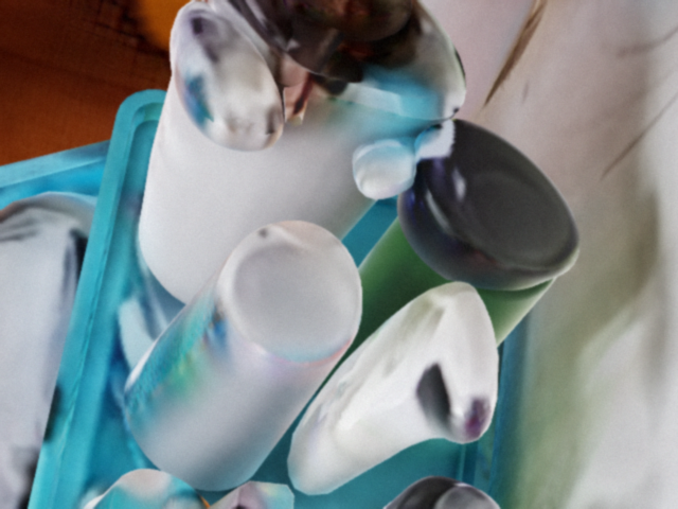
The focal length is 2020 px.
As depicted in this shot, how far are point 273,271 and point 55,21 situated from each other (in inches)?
26.29

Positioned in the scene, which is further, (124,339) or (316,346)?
(124,339)

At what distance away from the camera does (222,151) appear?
0.895 metres

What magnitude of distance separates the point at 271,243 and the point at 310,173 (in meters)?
0.049

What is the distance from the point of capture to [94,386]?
95.2 centimetres

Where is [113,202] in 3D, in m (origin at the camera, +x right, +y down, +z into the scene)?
(-0.112, -0.026, 1.002)

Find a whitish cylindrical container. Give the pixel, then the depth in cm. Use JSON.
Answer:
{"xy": [275, 317], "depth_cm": 83.7}

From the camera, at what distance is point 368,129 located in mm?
876

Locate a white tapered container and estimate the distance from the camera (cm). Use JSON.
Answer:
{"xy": [434, 390], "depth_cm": 81.5}

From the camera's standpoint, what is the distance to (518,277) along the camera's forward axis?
0.874m

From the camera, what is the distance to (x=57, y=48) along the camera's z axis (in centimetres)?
145.6

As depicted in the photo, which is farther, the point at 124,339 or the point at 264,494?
the point at 124,339

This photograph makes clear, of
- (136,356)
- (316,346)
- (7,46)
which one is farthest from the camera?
(7,46)

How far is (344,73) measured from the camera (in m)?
0.888

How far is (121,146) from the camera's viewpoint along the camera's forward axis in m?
1.021

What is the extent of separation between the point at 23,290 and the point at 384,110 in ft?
0.770

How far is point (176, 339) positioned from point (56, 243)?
0.539ft

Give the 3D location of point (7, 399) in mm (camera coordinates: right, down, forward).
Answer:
(-157, 69, 960)

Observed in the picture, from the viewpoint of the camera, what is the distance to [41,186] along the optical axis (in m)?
1.088
